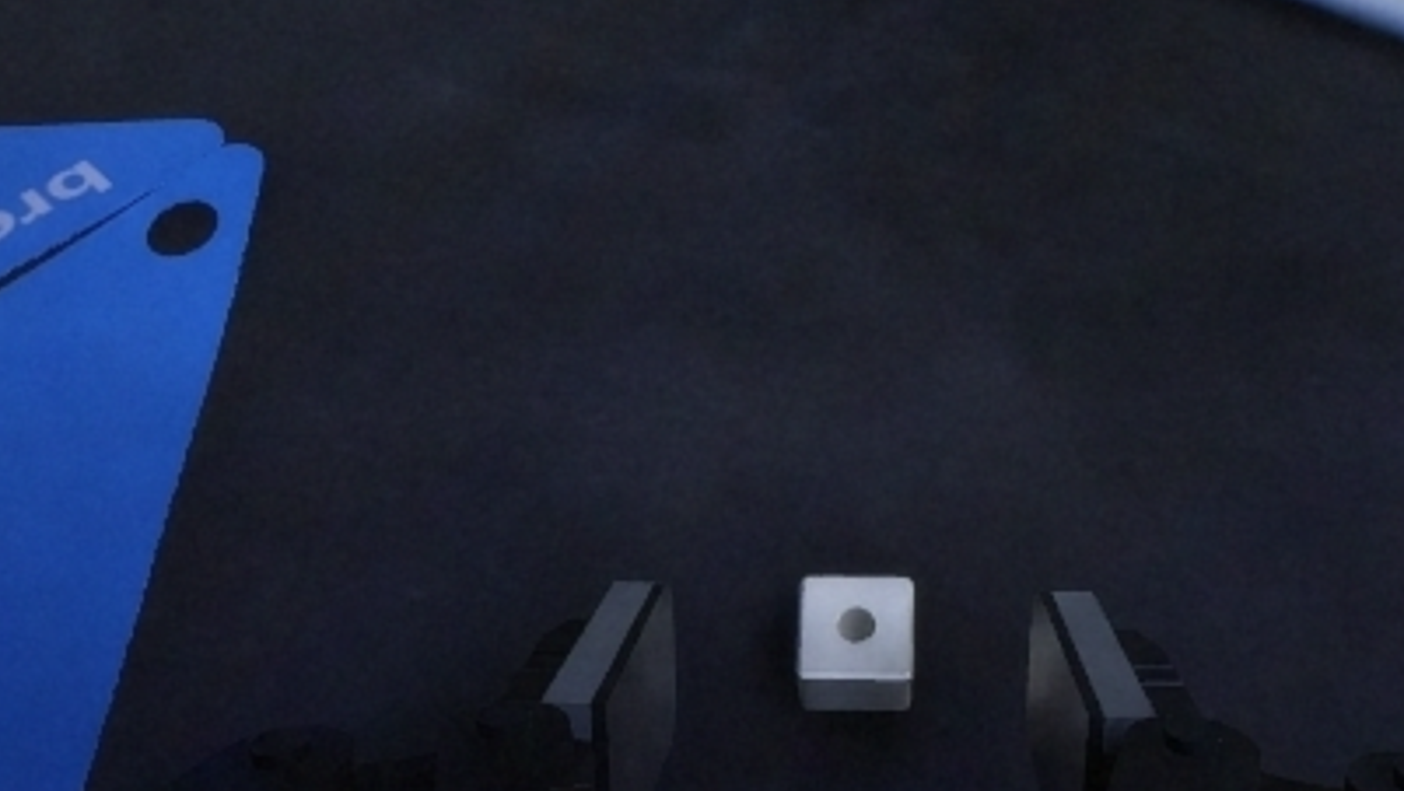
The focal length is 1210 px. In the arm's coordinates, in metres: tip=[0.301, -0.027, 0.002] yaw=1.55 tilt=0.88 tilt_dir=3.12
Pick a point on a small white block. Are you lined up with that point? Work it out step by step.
Small white block: at (824, 663)
Going straight down, the gripper lands at: (850, 754)
Offset right in the image ≈ -0.003 m
Offset up in the image ≈ 0.009 m
Image right, in the arm's axes = (cos(yaw), sin(yaw)) = (cos(1.55), sin(1.55)) = (0.021, 1.000)
Image up, in the arm's axes = (-sin(yaw), cos(yaw)) = (-1.000, 0.021)
Move = offset right × image right + offset up × image up = -0.003 × (0.021, 1.000) + 0.009 × (-1.000, 0.021) = (-0.009, -0.003) m
Goal = tip + move = (0.301, -0.027) + (-0.009, -0.003) = (0.292, -0.030) m
Length of the move = √((-0.009)² + (-0.003)²) = 0.009 m
Lined up (within 0.02 m)? 0.009 < 0.02, so yes
